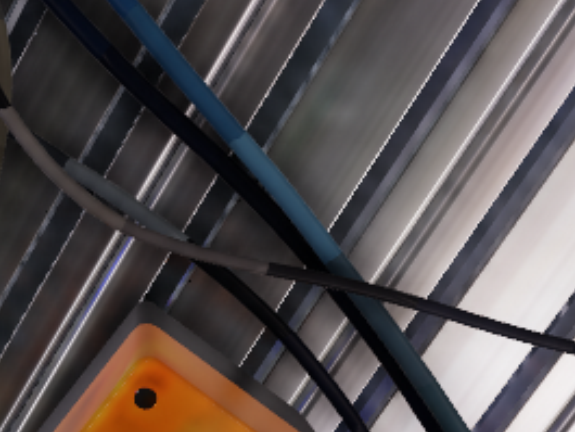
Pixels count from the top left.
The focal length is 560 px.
The range from the camera to pixel (259, 129) is 19.3 cm.
The range from the camera to pixel (328, 357) is 19.7 cm.
The range from the camera to pixel (532, 281) is 21.0 cm.
The range from the camera to pixel (406, 222) is 19.8 cm.
